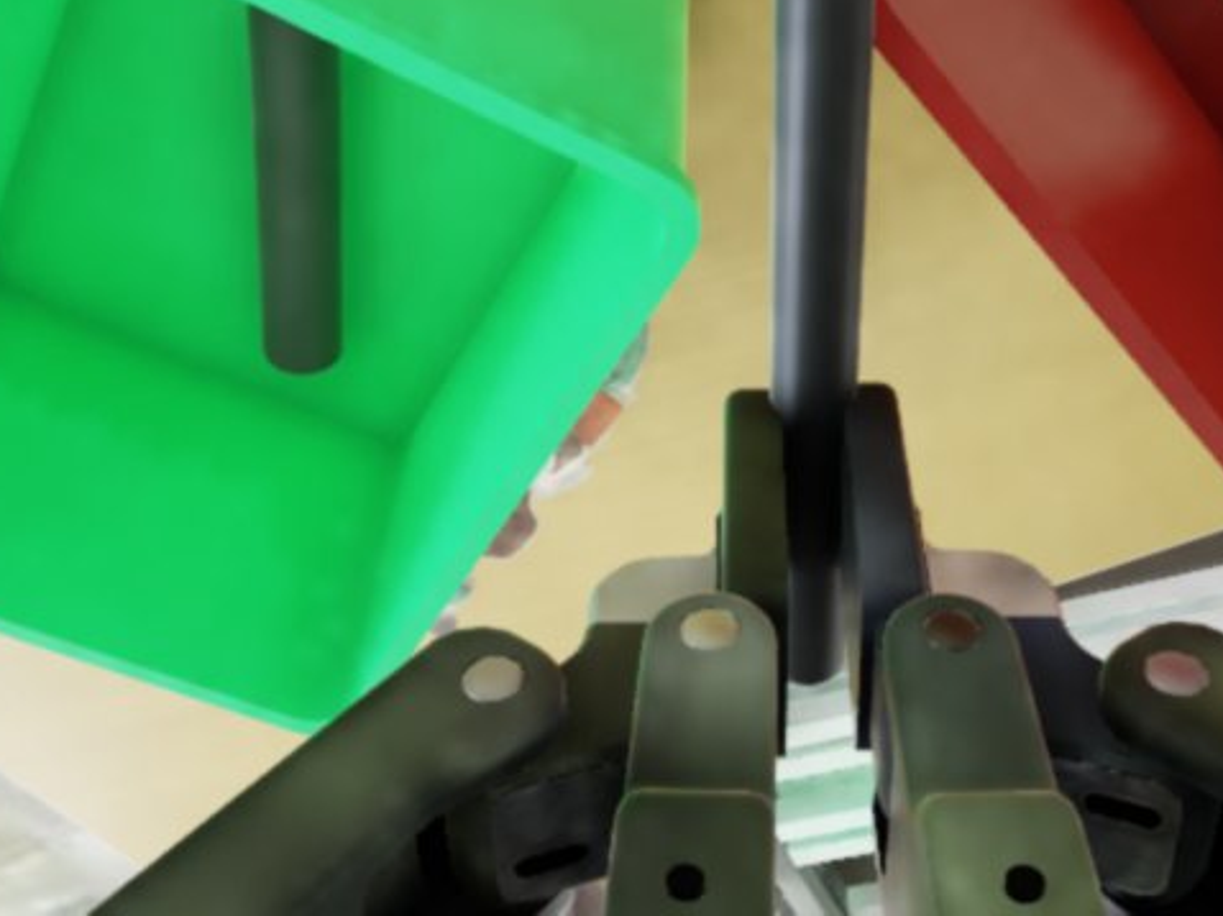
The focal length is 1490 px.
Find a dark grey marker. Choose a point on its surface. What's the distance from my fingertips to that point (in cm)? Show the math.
Where the fingertips would meet: at (808, 454), depth ≈ 17.6 cm
Dark grey marker: at (305, 106), depth ≈ 25.5 cm
Ahead = object depth - fingertip depth = 25.5 - 17.6 = 7.9 cm
Right of the fingertips ≈ -8.3 cm
Down from the fingertips ≈ -5.2 cm
Straight-line distance = sqrt(ahead^2 + right^2 + down^2) = sqrt(7.9^2 + (-8.3)^2 + (-5.2)^2) = 12.6 cm
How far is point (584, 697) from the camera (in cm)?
13.2
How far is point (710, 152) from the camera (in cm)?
28.2
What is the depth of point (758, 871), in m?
0.10
